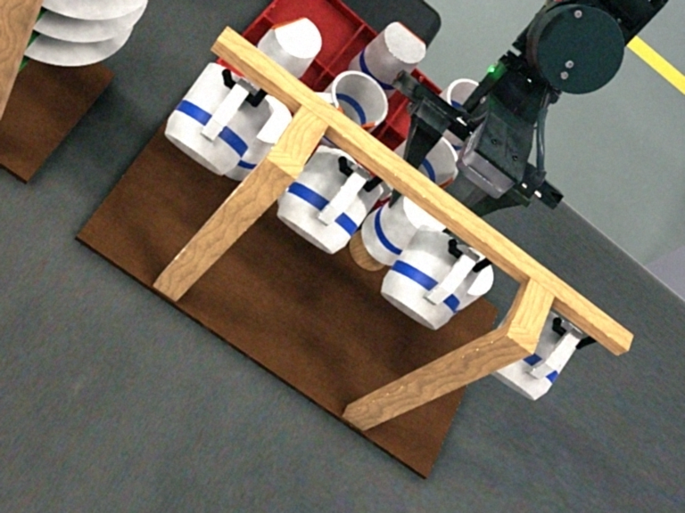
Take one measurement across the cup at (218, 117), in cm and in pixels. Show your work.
Physical size ≈ 5.5 cm
Endpoints: (186, 94), (252, 142)
Size in the image = √((252 - 186)² + (142 - 94)²) = 82 px
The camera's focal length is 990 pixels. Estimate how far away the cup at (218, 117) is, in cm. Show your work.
Distance = focal length · physical size / size in the image = 990 · 5.5 / 82 = 66.4 cm
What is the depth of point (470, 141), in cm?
72.9
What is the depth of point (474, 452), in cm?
87.4
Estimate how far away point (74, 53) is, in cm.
70.9
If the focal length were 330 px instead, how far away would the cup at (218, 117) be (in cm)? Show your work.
Distance = focal length · physical size / size in the image = 330 · 5.5 / 82 = 22.1 cm
